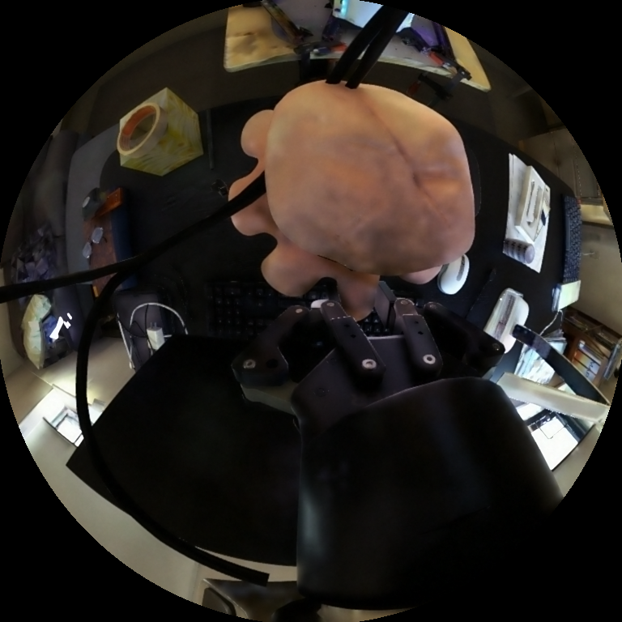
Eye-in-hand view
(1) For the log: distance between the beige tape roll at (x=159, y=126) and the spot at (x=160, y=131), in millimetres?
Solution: 10
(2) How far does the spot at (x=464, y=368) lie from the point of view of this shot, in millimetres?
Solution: 75
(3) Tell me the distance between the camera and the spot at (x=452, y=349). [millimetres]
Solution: 109
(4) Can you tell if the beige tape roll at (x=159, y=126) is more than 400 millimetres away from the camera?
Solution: no
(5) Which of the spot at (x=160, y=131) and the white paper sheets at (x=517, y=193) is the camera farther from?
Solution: white paper sheets at (x=517, y=193)
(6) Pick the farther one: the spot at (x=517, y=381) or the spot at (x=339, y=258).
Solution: spot at (x=517, y=381)
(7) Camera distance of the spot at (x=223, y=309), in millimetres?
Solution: 397
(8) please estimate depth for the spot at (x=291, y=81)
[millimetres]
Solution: 730
